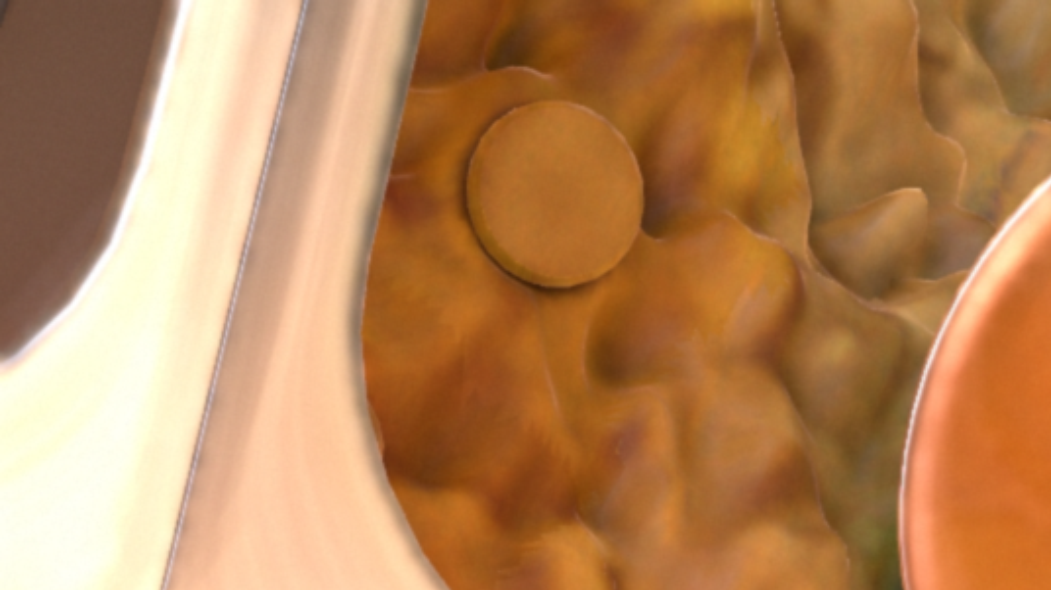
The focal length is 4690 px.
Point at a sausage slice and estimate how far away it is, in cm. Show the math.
Location: (559, 230)
Edge pixels: (554, 101), (554, 285)
Span in the image = 285 - 101 = 184 px
Actual span ~ 2.8 cm
Depth = focal length * actual span / span in the image = 4690 * 2.8 / 184 = 71.4 cm
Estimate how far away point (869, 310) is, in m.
0.72
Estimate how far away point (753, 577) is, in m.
0.69
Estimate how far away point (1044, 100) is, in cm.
79.0
